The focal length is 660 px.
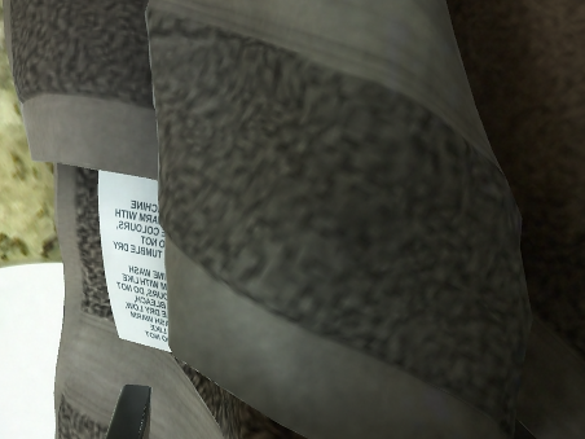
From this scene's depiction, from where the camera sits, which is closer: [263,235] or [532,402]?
[263,235]

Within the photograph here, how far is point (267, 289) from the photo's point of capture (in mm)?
107

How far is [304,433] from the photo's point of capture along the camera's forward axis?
109mm

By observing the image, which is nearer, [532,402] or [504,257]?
[504,257]

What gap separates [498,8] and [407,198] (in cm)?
8.2

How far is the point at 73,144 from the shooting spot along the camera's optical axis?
15.9 cm

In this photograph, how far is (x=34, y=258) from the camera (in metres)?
0.21

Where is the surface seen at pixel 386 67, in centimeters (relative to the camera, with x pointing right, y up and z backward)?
(1.4, 2.4, -10.6)

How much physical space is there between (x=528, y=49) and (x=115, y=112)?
0.329 ft

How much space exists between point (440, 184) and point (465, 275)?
0.02 metres

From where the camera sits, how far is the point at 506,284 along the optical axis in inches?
4.76

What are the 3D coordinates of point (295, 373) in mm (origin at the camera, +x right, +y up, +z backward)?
(0, -25, -110)

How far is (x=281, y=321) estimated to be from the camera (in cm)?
10.8

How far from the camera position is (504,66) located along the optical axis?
168 millimetres

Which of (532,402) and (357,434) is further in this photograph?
(532,402)

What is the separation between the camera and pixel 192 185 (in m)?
0.12

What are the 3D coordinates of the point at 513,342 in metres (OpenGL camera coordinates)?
(0.037, -0.021, -0.120)

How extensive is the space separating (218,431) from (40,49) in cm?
10.9

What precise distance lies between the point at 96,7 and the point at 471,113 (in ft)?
0.33

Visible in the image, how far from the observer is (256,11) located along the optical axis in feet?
0.39
